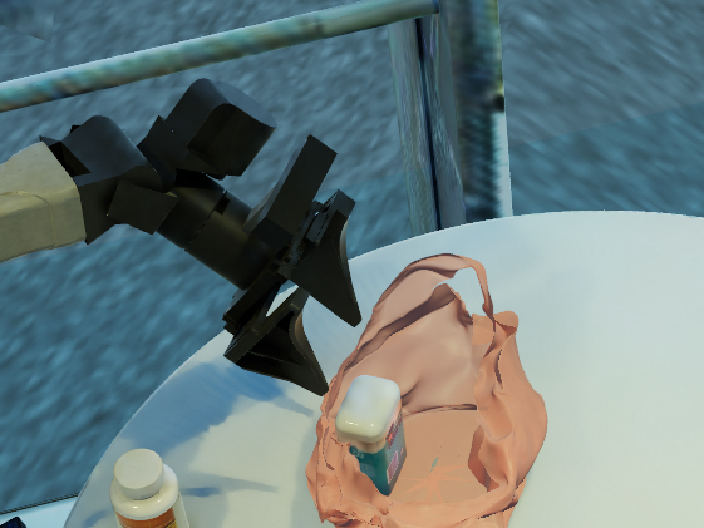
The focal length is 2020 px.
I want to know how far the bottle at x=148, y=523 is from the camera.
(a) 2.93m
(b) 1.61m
b

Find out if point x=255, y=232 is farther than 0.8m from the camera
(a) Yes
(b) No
a

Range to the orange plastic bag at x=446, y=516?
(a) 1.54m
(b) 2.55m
a

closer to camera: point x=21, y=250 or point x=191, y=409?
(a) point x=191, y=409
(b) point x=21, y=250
b

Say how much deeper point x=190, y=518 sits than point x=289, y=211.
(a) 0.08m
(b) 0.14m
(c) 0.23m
c

